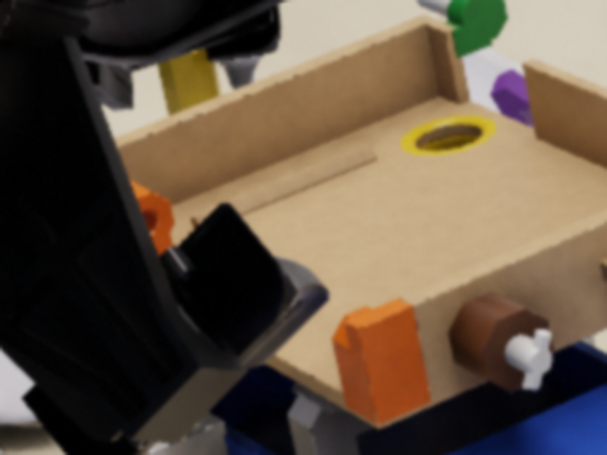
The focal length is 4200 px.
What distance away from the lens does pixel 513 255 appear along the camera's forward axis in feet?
3.439

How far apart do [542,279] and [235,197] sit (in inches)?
5.60

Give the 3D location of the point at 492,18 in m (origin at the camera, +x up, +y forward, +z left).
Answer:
(0.060, 1.204, -0.054)

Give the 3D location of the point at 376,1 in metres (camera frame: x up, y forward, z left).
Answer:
(0.088, 1.640, -0.028)

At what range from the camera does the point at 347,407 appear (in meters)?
1.049

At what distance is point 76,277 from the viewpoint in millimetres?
769

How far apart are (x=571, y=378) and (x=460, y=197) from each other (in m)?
0.068

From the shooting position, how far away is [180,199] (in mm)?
1182

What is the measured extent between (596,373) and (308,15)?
0.497 metres

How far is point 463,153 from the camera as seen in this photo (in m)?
1.174

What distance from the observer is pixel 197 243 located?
0.788 metres

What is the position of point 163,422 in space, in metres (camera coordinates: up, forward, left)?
(-0.036, 0.767, 0.026)

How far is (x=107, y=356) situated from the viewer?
2.529ft

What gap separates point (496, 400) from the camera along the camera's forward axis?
3.908 feet

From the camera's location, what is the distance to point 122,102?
57.30 inches
